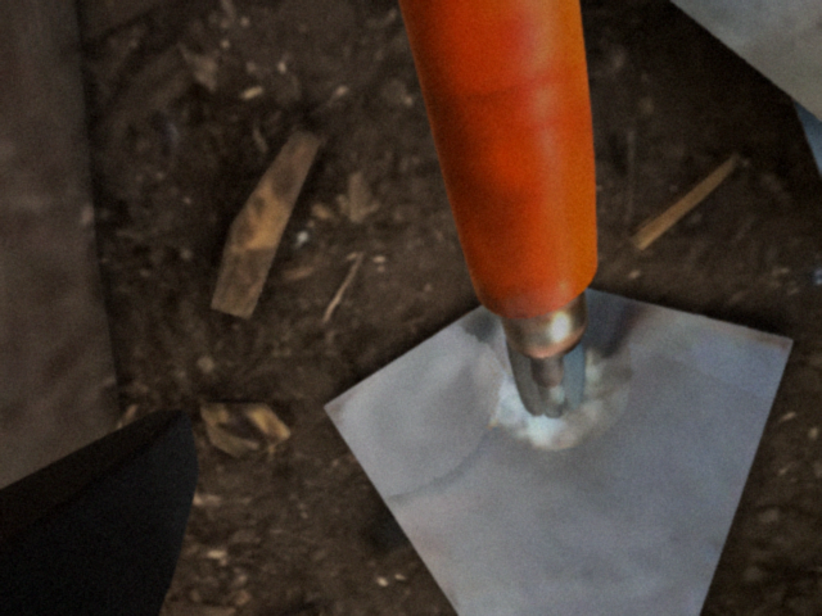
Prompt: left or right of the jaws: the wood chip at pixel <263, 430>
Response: left

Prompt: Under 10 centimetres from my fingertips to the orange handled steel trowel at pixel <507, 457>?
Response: No

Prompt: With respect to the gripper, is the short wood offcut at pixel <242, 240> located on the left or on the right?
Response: left

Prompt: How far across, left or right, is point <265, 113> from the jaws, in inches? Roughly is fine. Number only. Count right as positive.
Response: -2

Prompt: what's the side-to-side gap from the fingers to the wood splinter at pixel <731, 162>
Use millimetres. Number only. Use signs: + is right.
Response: 62

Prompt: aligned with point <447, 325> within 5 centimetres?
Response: Yes

